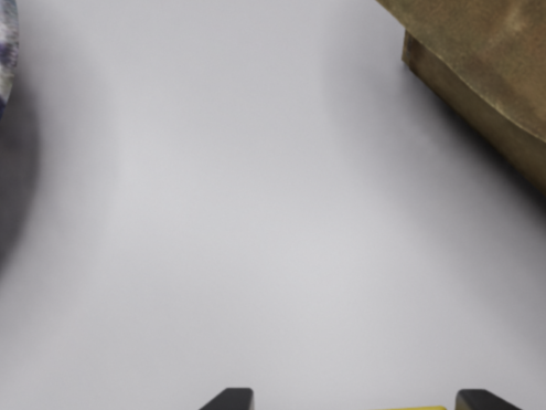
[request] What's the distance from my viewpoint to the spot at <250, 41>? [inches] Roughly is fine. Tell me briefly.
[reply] About 8 inches.
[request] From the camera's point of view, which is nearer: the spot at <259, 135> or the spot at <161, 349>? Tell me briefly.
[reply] I'd say the spot at <161, 349>.
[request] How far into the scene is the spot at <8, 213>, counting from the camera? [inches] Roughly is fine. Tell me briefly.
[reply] It's 7 inches away.
